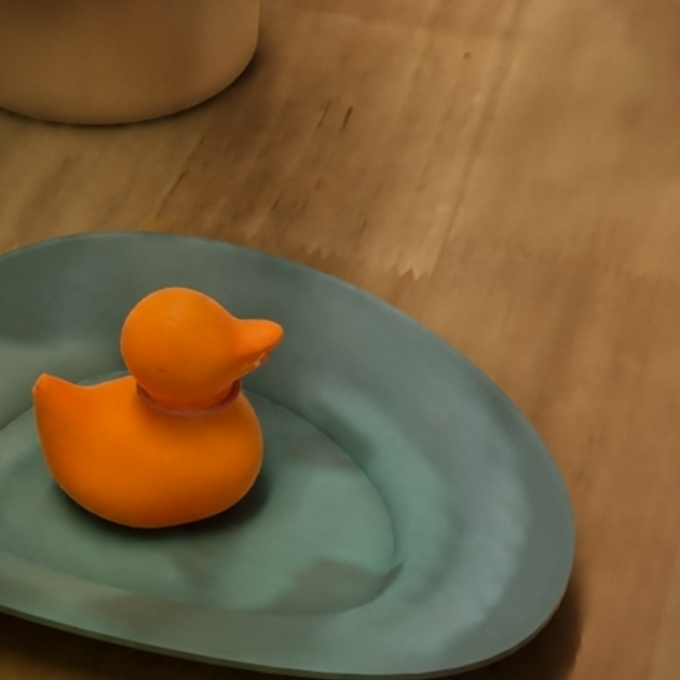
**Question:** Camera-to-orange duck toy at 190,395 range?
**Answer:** Its depth is about 18.5 inches.

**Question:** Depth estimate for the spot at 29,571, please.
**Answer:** It's about 18.3 inches away.

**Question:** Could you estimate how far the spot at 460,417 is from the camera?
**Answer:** I'd estimate 19.6 inches.

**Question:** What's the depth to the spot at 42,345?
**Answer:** Roughly 20.5 inches from the viewpoint.

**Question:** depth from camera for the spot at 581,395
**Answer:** Roughly 21.1 inches from the viewpoint.

